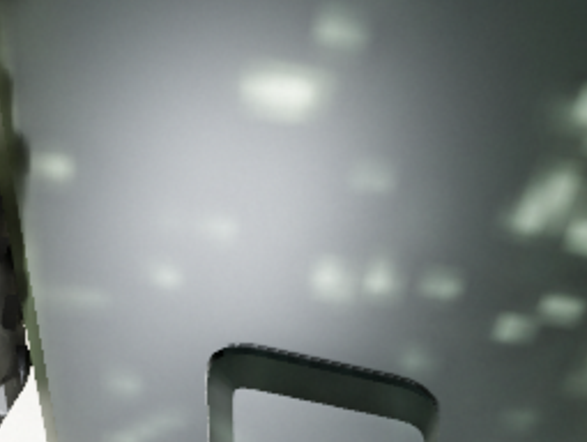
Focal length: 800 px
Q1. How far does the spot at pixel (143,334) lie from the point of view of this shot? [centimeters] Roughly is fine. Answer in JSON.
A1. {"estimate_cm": 7}

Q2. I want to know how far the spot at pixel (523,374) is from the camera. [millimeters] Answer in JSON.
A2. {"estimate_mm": 69}

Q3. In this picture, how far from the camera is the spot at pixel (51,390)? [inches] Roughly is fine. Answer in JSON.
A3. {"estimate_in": 3}

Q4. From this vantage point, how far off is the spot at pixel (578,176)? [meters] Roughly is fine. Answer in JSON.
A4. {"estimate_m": 0.06}

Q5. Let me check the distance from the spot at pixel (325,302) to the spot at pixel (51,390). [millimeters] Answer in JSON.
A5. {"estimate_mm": 26}

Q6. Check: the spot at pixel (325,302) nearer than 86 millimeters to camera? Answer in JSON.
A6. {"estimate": true}

